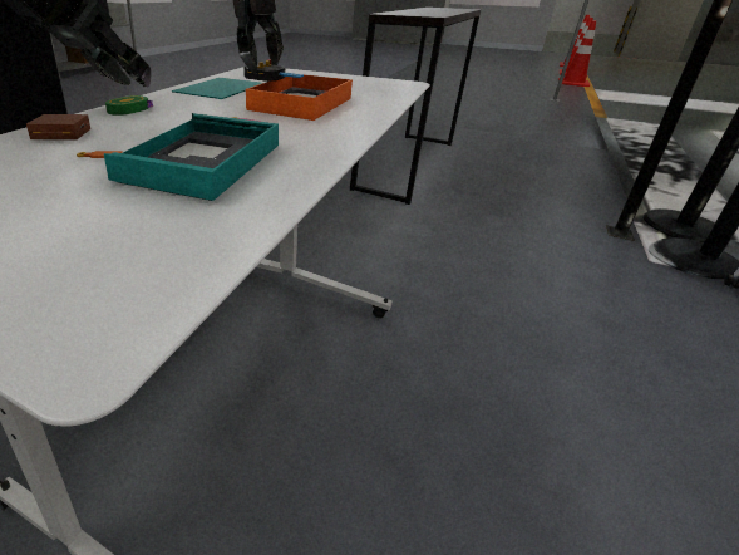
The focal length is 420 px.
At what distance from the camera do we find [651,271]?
6.767ft

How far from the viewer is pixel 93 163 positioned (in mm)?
531

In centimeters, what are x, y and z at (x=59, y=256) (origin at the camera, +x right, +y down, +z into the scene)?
(-30.4, -2.1, 35.9)

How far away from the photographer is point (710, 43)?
1.781 m

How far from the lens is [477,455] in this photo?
4.023 ft

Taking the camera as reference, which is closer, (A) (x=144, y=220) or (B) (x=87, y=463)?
(A) (x=144, y=220)

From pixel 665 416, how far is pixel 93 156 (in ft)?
5.157

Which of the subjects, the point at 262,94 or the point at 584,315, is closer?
the point at 262,94

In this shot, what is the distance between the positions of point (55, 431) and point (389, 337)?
39.23 inches

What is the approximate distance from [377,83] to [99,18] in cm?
77.6

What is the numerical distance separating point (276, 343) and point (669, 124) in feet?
6.047

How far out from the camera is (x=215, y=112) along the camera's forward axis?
789 millimetres

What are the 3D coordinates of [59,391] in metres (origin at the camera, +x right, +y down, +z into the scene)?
(-0.206, 0.073, 0.257)

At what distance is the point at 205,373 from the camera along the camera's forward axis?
4.073 ft

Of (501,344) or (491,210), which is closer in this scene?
(501,344)

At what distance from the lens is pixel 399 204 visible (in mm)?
2294

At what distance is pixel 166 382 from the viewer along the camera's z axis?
119.2cm
